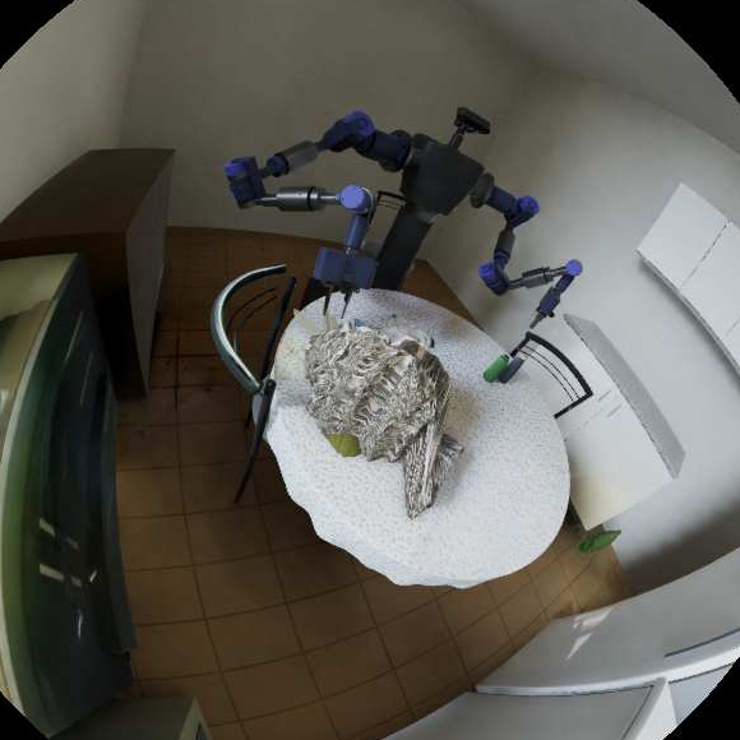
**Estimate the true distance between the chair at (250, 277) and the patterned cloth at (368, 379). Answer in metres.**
about 0.465 m

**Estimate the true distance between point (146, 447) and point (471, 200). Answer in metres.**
about 1.777 m

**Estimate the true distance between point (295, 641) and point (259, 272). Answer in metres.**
about 1.241 m

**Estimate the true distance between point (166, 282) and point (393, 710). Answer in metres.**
about 2.598 m

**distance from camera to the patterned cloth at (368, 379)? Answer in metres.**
about 0.563 m

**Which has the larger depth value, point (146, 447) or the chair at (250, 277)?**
point (146, 447)

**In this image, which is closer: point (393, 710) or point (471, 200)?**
point (393, 710)

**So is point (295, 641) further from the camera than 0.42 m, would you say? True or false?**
true

